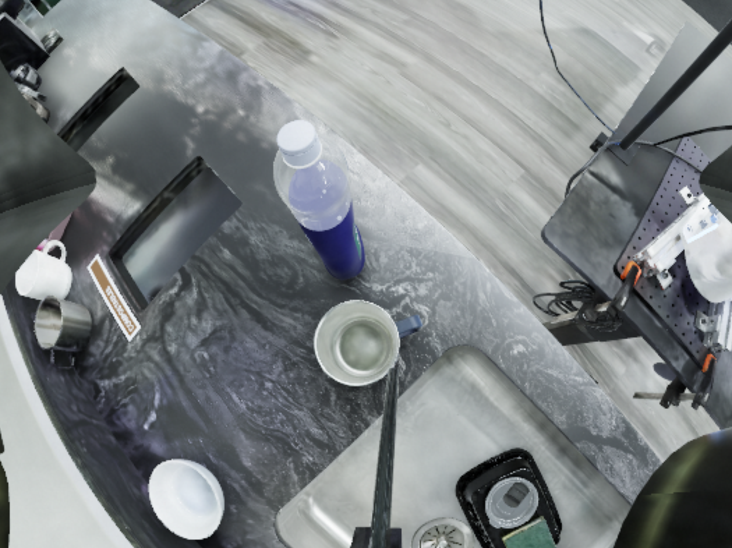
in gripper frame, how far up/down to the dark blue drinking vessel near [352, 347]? Up 11.0 centimetres
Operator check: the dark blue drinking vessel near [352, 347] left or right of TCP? Left
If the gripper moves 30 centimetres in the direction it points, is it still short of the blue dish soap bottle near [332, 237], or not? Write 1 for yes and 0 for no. 0
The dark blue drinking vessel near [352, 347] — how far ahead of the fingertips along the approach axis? 29.3 centimetres
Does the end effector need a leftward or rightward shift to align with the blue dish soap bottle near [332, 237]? Left
